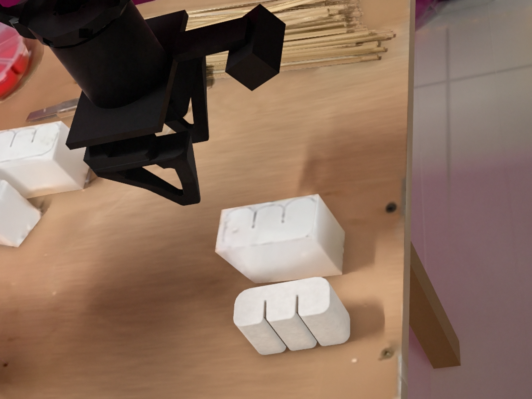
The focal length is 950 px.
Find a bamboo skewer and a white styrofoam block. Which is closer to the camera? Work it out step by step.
Bamboo skewer: pixel (331, 42), depth ≈ 83.4 cm
White styrofoam block: pixel (297, 303), depth ≈ 63.6 cm
Comparison: 63.6 < 83.4
Answer: white styrofoam block
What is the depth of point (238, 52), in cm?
56.1
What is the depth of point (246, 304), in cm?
65.2
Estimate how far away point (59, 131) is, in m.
0.833
